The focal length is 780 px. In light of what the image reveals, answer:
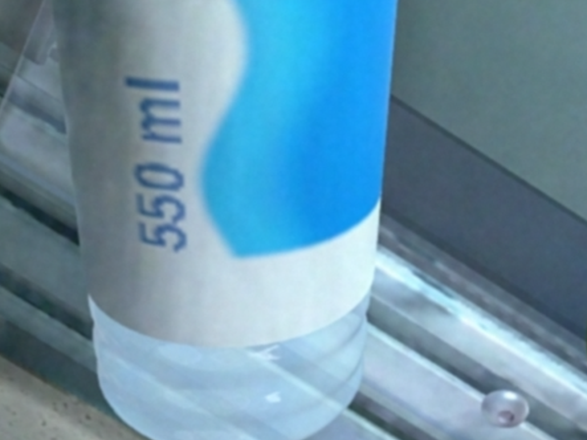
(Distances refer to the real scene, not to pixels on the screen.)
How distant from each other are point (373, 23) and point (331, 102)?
0.015 m

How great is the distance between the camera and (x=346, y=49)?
12.9 cm

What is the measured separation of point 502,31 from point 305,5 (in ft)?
0.236

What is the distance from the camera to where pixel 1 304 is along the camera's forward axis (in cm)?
24.0

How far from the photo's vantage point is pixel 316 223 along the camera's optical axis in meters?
0.141

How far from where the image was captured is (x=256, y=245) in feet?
0.452

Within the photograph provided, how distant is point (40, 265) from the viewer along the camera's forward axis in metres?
0.230

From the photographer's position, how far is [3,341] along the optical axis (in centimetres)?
26.0

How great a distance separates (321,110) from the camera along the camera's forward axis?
0.131 meters

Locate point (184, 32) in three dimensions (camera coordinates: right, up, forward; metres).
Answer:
(-0.017, 0.029, 0.119)

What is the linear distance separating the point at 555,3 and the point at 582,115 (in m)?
0.027

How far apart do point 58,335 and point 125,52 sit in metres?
0.143

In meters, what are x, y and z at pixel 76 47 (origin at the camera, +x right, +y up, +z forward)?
(-0.037, 0.030, 0.130)

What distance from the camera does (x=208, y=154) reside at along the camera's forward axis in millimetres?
128

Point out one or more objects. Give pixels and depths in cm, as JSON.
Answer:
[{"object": "large clear bottle", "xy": [278, 171], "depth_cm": 13.2}]
